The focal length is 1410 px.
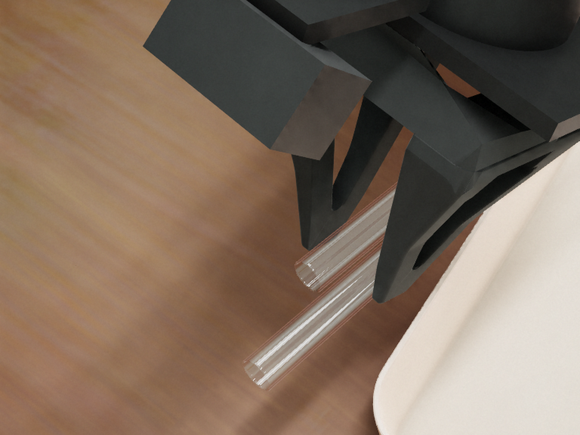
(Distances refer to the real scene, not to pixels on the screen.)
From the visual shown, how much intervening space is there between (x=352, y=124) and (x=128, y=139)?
0.09 m

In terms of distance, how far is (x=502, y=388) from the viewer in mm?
502

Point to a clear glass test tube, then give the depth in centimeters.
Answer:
[358, 242], 43.9 centimeters

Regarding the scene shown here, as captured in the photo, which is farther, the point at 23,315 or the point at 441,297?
the point at 23,315

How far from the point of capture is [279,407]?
50.6cm

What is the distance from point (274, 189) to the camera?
55.8 centimetres

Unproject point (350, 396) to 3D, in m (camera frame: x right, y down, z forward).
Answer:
(0.022, 0.064, 0.507)

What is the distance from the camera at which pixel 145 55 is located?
598 millimetres

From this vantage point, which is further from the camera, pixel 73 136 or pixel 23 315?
pixel 73 136

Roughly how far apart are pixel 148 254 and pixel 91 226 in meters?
0.03

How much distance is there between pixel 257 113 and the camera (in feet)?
1.01

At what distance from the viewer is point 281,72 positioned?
30.6 cm

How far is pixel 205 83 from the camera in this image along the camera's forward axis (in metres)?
0.31

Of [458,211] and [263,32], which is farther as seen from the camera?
[458,211]

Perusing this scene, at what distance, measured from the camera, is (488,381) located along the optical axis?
0.50m

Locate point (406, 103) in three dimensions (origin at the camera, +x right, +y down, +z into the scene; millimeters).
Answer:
(31, -30, 371)

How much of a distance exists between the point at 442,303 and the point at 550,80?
145mm

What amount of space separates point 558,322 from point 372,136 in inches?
4.96
